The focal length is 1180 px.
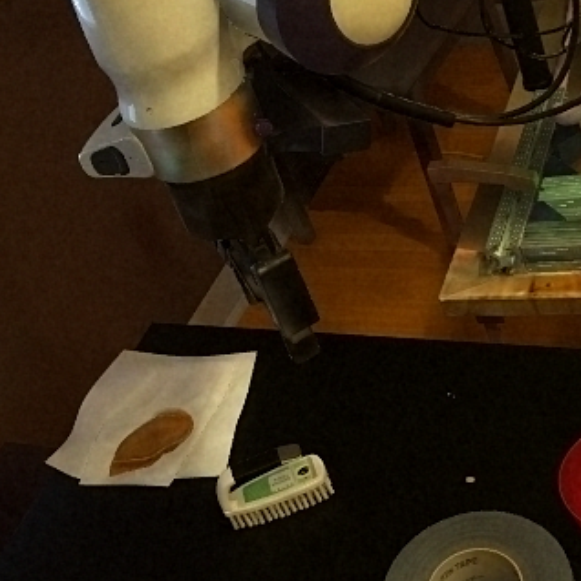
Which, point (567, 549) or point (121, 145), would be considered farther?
point (567, 549)

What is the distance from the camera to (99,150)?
0.810m

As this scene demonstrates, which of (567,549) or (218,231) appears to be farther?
(567,549)

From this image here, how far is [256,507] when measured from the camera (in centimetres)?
111.0

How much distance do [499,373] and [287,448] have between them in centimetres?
23.1

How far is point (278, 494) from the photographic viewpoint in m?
1.108

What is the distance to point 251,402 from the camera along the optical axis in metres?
1.262

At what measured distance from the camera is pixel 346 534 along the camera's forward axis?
3.558 feet

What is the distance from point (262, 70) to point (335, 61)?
0.561ft

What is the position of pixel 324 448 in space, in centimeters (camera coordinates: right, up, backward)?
(3.4, -15.8, -117.5)

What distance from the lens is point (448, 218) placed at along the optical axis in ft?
4.329

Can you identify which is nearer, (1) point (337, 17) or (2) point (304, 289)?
(1) point (337, 17)

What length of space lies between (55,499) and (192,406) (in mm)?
175

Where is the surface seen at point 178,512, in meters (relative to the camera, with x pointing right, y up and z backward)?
(-0.112, -0.222, -1.177)

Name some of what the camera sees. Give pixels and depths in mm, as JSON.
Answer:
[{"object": "napkins", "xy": [176, 380], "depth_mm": 1326}]

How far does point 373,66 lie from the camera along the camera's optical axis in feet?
7.504

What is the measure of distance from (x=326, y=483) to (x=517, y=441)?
0.603 ft

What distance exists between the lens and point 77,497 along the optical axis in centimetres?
124.2
